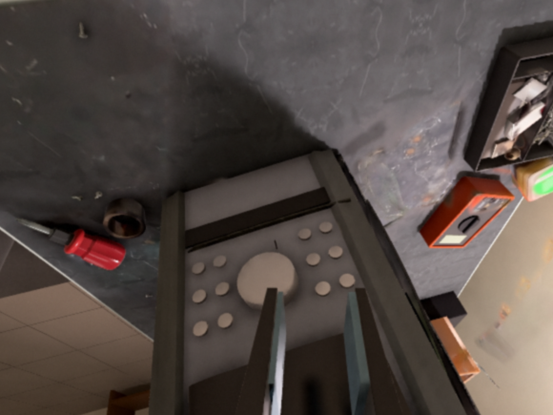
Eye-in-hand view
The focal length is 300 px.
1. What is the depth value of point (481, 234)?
49.0 cm
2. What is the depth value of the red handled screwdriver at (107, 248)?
33.8 cm
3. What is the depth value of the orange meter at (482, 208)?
38.2 cm
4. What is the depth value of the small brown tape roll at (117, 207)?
31.0 cm
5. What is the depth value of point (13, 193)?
29.9 cm
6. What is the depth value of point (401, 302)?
19.0 cm
